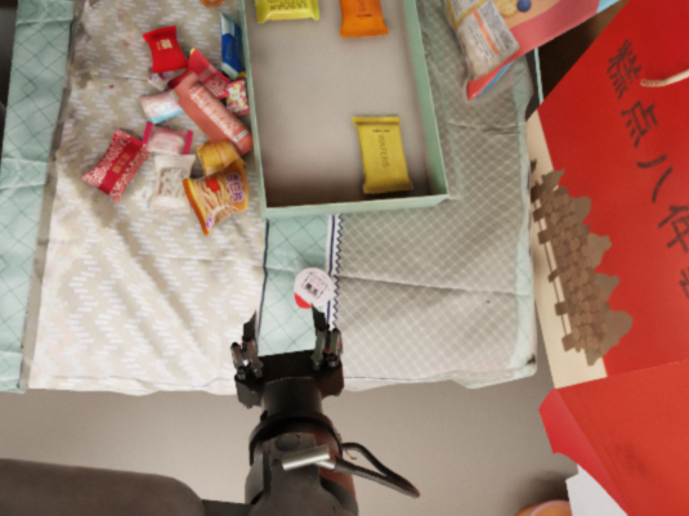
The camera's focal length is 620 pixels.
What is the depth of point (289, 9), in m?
0.81
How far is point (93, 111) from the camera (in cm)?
76.3
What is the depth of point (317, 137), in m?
0.79
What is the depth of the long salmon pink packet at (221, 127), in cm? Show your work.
True size ≈ 11.5 cm
Opposite edges: (179, 83), (245, 152)
Size in the image = √((245 − 179)² + (152 − 83)²) = 95 px
Distance = focal length × true size ÷ size in the image = 620 × 11.5 ÷ 95 = 75.1 cm
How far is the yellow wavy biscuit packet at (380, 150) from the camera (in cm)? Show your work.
True size ≈ 10.0 cm
Opposite edges: (375, 117), (388, 191)
Size in the image = √((388 − 375)² + (191 − 117)²) = 75 px
Distance = focal length × true size ÷ size in the image = 620 × 10.0 ÷ 75 = 82.7 cm
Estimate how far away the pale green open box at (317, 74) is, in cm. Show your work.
True size ≈ 23.0 cm
Opposite edges: (247, 82), (425, 63)
Size in the image = √((425 − 247)² + (82 − 63)²) = 179 px
Distance = focal length × true size ÷ size in the image = 620 × 23.0 ÷ 179 = 79.7 cm
